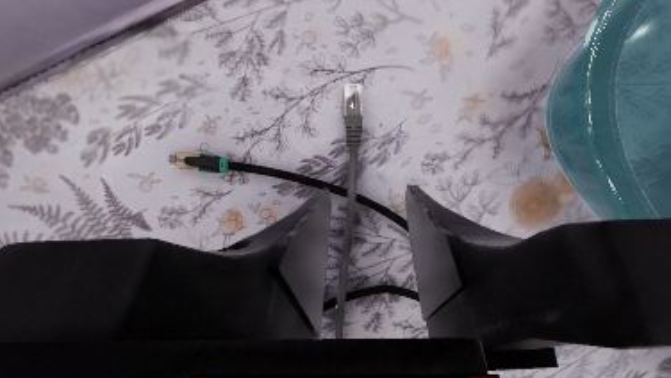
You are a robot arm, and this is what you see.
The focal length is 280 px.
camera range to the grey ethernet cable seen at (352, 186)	197 millimeters.
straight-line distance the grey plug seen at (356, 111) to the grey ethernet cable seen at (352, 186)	52 millimeters.
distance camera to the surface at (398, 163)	206 millimeters.
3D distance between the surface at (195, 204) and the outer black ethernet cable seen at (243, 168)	47 millimeters.
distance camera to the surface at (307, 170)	211 millimeters.
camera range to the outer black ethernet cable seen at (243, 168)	206 millimeters.
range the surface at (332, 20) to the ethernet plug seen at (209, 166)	134 millimeters.
